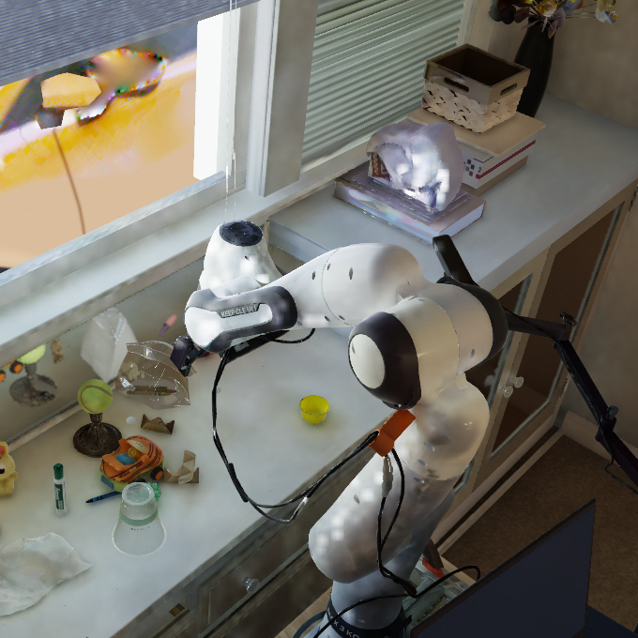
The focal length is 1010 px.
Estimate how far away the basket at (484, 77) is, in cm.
243.4
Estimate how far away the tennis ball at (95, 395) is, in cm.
190.1
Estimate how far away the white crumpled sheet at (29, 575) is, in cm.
171.0
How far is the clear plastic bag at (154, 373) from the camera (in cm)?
209.3
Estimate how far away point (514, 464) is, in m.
3.206
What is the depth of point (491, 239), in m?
2.209
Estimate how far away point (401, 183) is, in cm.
216.8
